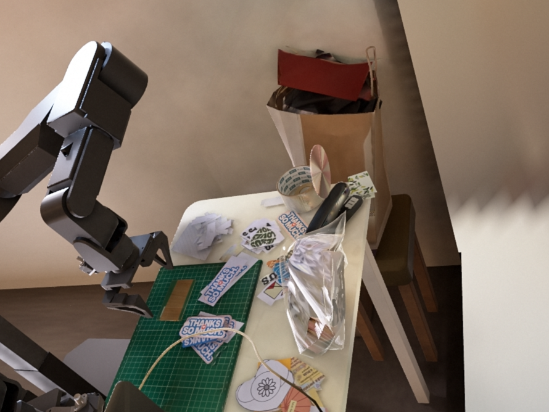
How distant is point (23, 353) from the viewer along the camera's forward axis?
1.20 metres

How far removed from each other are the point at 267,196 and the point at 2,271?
1814mm

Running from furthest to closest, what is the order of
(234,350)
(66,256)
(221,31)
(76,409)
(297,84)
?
(66,256)
(221,31)
(297,84)
(234,350)
(76,409)

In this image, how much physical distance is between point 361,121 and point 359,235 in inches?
10.41

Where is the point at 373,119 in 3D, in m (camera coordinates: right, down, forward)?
(0.193, -0.169, 1.059)

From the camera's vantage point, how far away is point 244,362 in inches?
32.87

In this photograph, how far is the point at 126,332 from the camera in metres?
2.05

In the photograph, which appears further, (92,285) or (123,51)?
(92,285)

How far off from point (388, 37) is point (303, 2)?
0.661 feet

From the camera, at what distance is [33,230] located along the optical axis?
2.09m

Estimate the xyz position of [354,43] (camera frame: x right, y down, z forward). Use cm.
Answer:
(17.8, -36.3, 120.8)

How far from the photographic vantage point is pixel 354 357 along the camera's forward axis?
5.340 feet

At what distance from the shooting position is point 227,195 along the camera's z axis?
1.69 meters

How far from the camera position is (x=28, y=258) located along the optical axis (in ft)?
7.42

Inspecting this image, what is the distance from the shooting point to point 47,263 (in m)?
2.26

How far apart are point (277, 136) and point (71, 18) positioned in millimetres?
591

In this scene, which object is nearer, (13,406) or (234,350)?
(13,406)
